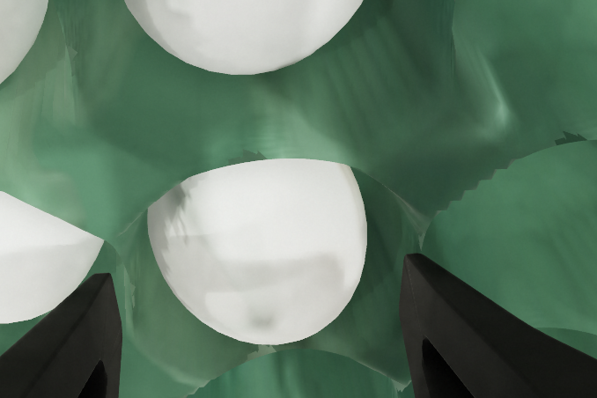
Are the gripper and the surface at (x=76, y=267) aligned to within 2 centimetres? Format: JSON
Answer:
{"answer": false}
Teleop check — nudging the hand 4 centimetres forward, would it still be short of the surface at (x=306, y=59)? Format: JSON
Answer:
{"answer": false}
How far forward must the end effector still travel before its fingertips draw even with the surface at (x=76, y=267), in centimeters? Format: JSON
Answer:
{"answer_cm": 1.0}
teleop check: sideways distance from claw to the surface at (x=306, y=59), in centimeters? Format: JSON Positive means right.
Answer:
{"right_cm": 1.0}
how far sideways is the surface at (x=281, y=99) from the tool tip
Use centimeters. Format: JSON Use signs: + is right.
Answer:
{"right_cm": 0.5}
Along the approach axis only, how far from the fingertips to the surface at (x=281, y=99), in centimeters? Format: JSON
Answer:
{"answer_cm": 1.5}
